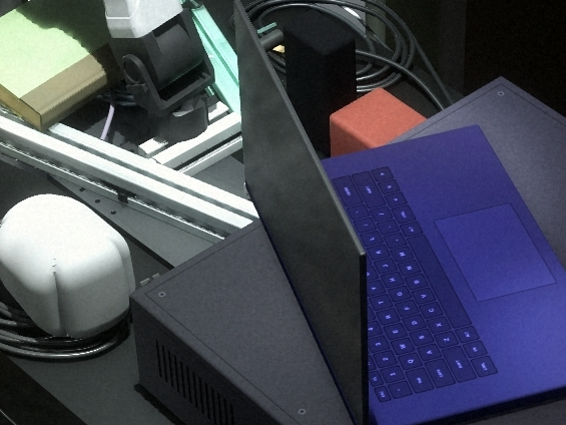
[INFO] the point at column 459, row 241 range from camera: 2.05 metres
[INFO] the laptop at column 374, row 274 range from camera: 2.02 metres
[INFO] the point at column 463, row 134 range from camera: 2.16 metres
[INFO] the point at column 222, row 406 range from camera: 1.98 metres
